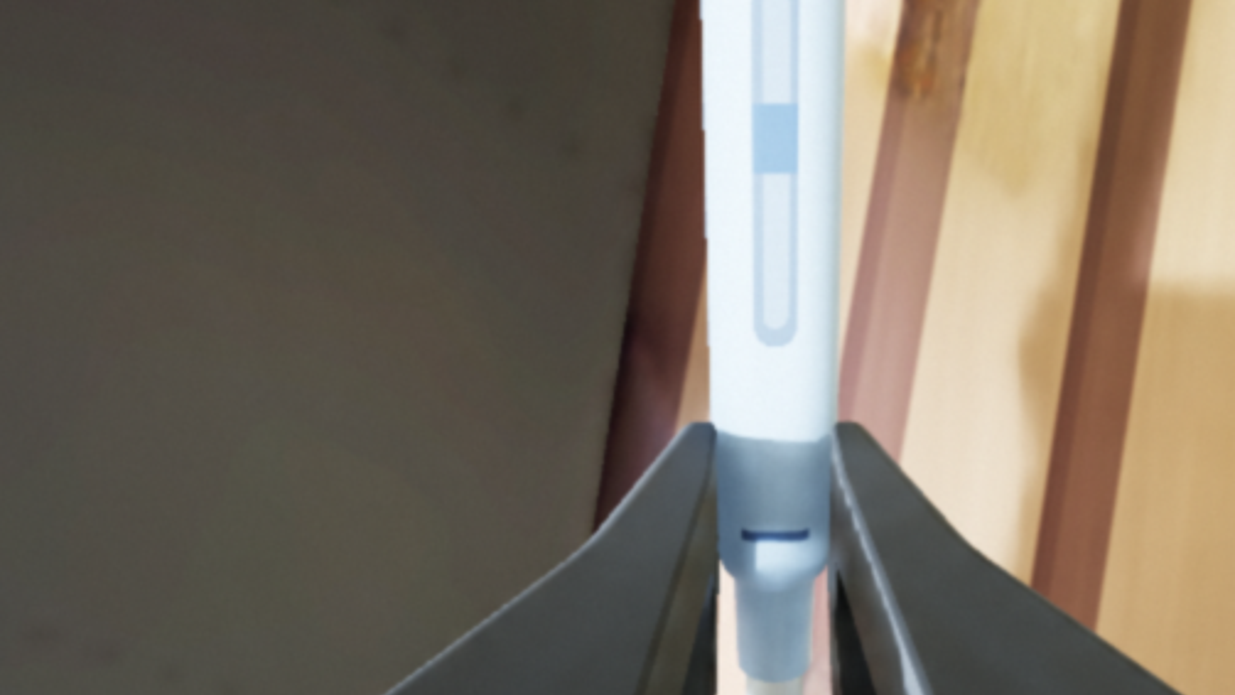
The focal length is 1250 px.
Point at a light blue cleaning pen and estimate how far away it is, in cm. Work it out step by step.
Pixel: (786, 293)
Endpoints: (710, 336), (839, 336)
Apparent size = 839 - 710 = 129 px
True size: about 1.2 cm
Distance = focal length * true size / apparent size = 1250 * 1.2 / 129 = 11.6 cm
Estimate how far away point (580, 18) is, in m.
0.180
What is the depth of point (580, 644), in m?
0.073
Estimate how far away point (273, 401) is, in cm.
15.7
